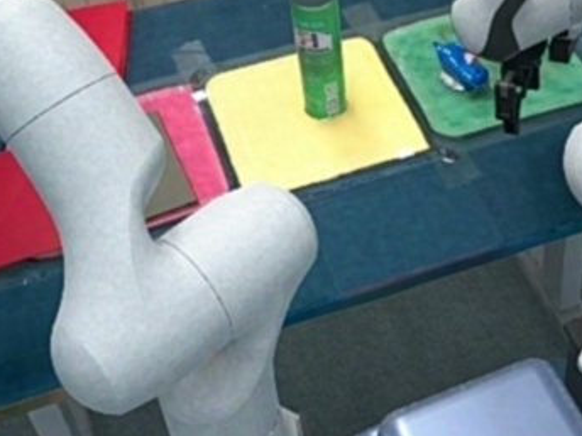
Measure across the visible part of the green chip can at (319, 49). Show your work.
True size ≈ 6.2 cm
Edge pixels: (298, 52), (341, 47)
Size in pixels = √((341 − 298)² + (52 − 47)²) = 43 px
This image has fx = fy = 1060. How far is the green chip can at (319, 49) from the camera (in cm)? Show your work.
Distance from the camera = focal length × true size ÷ size in pixels = 1060 × 6.2 ÷ 43 = 152.8 cm
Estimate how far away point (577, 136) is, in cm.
101.4
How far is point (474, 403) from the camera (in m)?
1.189
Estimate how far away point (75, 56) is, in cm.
88.6
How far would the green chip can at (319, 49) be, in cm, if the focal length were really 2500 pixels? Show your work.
Distance from the camera = focal length × true size ÷ size in pixels = 2500 × 6.2 ÷ 43 = 360.5 cm
